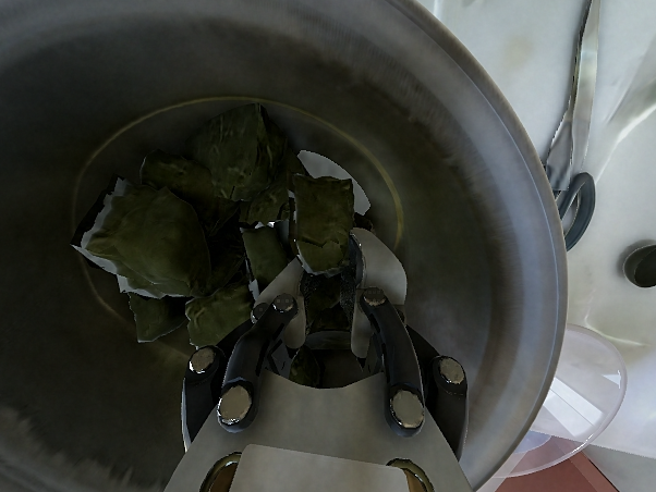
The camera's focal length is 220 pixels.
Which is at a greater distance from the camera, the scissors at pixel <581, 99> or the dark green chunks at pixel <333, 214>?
The scissors.
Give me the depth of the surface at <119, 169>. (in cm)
Approx. 13.1 centimetres.
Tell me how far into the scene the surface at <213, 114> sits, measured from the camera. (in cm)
Approx. 13.2 centimetres.
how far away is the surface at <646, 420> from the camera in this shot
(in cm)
Approx. 28.0 centimetres.
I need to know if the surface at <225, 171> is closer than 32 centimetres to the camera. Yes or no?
Yes.
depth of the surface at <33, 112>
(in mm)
Approx. 77 millimetres.
